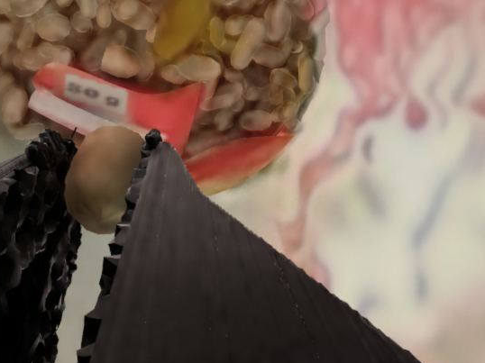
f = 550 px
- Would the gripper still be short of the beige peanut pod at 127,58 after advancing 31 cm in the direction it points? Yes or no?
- no
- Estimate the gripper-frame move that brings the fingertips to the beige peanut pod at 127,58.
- left by 1.9 cm, down by 4.4 cm and forward by 15.3 cm
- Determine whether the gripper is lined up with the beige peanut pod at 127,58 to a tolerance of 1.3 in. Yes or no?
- no
